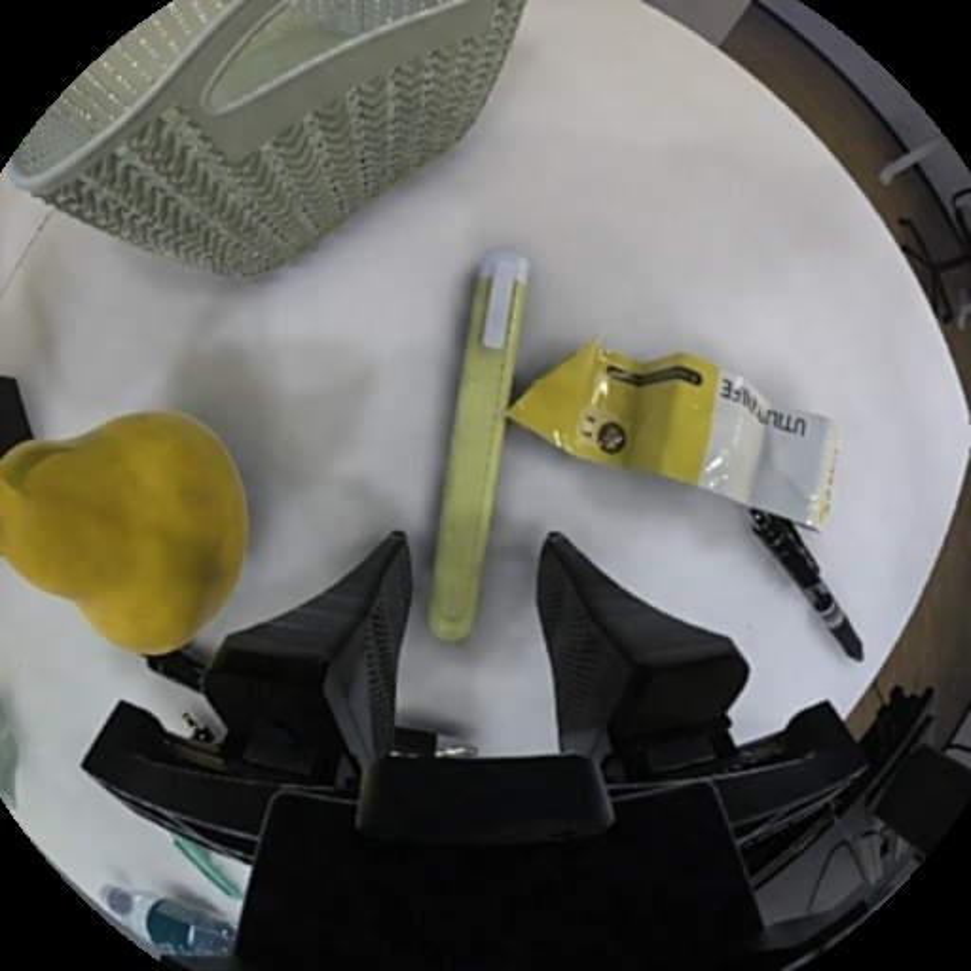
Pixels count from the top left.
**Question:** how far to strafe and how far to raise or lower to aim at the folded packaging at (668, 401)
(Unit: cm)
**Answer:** Right: 5.7 centimetres; up: 4.8 centimetres

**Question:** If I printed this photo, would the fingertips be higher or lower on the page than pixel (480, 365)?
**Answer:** Lower

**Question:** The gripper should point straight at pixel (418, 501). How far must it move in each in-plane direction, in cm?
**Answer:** Left: 1.8 centimetres; up: 1.3 centimetres

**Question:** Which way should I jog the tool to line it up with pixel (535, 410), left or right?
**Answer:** Right

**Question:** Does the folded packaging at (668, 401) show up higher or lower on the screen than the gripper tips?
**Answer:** Higher

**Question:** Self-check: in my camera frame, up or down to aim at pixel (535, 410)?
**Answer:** Up

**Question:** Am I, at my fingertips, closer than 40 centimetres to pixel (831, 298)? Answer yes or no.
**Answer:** Yes

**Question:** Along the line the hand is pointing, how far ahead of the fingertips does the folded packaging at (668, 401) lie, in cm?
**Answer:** 0.6 centimetres

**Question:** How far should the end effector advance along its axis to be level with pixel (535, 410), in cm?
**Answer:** 1.1 centimetres

